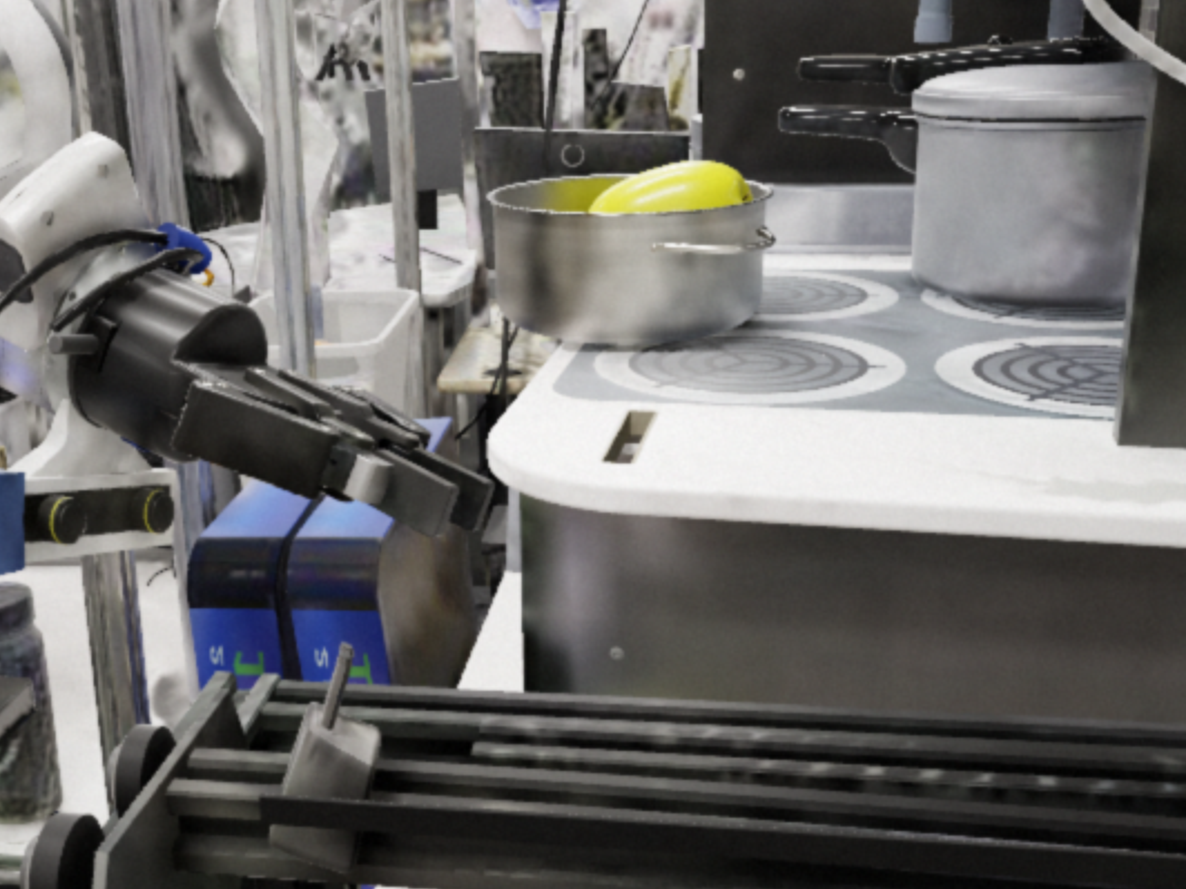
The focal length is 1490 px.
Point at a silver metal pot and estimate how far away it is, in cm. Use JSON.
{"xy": [687, 297], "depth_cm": 59.4}
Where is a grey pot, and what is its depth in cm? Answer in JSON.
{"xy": [1071, 192], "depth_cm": 62.6}
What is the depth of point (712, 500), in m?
0.44
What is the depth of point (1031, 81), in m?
0.63
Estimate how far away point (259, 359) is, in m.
0.65
